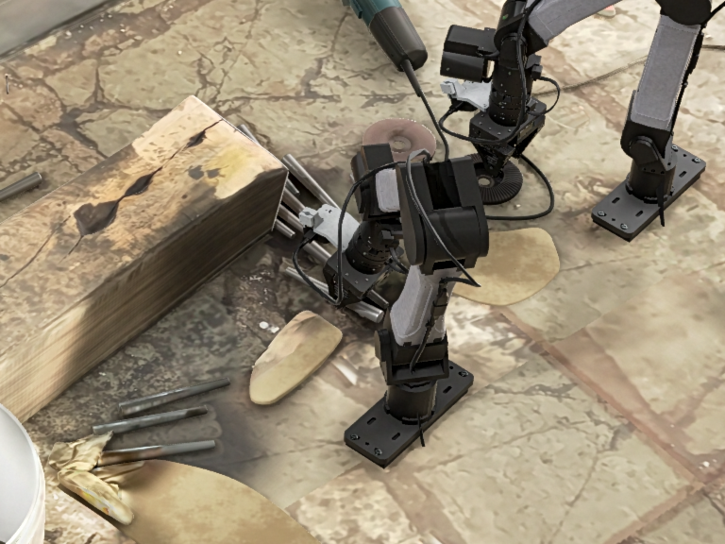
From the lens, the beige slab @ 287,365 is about 377 centimeters away.
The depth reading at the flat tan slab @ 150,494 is 362 centimeters.
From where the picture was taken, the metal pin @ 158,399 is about 372 centimeters away.
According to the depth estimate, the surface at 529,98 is 398 centimeters from the camera.
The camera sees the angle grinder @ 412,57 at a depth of 420 centimeters.
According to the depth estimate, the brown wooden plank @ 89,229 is 377 centimeters from the camera.
